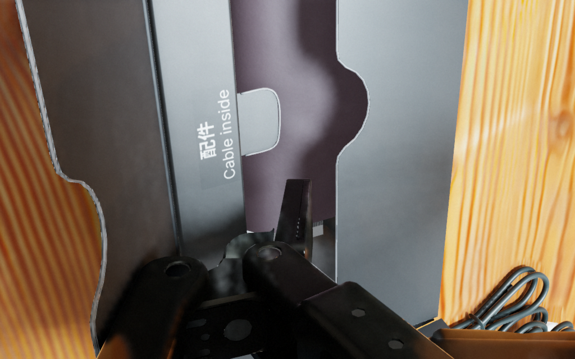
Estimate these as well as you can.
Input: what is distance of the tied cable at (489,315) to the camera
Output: around 31.7 cm
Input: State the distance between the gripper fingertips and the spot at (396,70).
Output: around 3.9 cm
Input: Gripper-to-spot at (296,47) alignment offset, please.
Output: left by 4.5 cm, then up by 4.1 cm
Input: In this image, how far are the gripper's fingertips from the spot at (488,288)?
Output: around 18.2 cm
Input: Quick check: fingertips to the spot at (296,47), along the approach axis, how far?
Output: around 1.0 cm
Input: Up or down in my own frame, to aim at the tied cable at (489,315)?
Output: down
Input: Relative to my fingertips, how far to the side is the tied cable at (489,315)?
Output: right by 5.9 cm
